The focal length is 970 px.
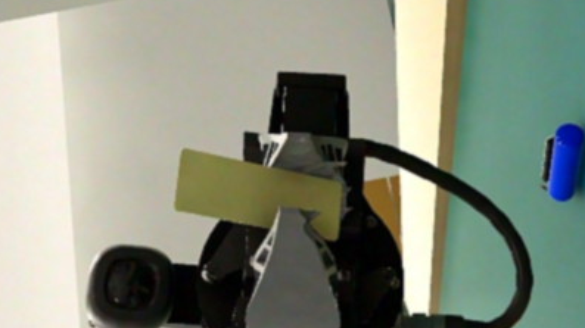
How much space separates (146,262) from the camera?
332 mm

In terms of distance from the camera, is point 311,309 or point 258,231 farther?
point 258,231

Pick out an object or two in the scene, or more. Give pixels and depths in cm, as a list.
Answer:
- blue battery (556,162): 60.0 cm

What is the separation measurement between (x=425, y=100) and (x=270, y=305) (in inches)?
40.90

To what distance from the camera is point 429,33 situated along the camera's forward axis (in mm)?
1089

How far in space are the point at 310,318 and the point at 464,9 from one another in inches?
28.49

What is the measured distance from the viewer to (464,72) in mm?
1017

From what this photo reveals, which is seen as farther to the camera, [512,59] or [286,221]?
[512,59]

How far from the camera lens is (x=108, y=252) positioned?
33.1 centimetres

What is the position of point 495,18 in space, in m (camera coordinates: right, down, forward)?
(0.167, -0.120, 0.797)

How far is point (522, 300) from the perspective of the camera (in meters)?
0.392

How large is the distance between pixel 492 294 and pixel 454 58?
0.288 m

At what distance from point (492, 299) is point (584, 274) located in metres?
0.477

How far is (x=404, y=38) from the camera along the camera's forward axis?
1.386 meters

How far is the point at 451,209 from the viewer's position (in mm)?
1372

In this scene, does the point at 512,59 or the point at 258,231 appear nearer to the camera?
the point at 258,231

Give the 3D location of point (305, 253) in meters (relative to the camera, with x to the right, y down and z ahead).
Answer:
(0.003, 0.022, 0.233)

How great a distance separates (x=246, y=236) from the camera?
31.4cm
